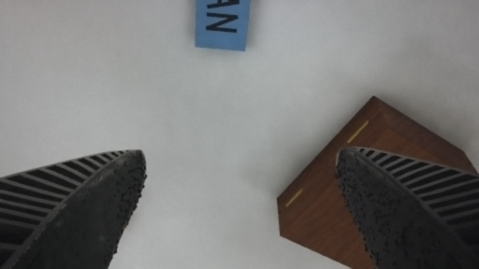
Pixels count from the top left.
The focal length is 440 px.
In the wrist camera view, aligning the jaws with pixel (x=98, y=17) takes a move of 6.1cm to the left and 3.5cm up.
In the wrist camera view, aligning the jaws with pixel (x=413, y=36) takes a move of 7.5cm to the right and 2.7cm up.
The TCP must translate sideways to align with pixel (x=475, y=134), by 11.9cm to the right.
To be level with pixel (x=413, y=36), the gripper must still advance 6.7cm.
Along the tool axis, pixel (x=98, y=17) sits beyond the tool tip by 6.6cm.
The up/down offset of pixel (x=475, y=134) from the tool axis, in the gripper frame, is 2.3cm down.
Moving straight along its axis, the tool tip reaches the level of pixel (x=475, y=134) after 7.9cm.
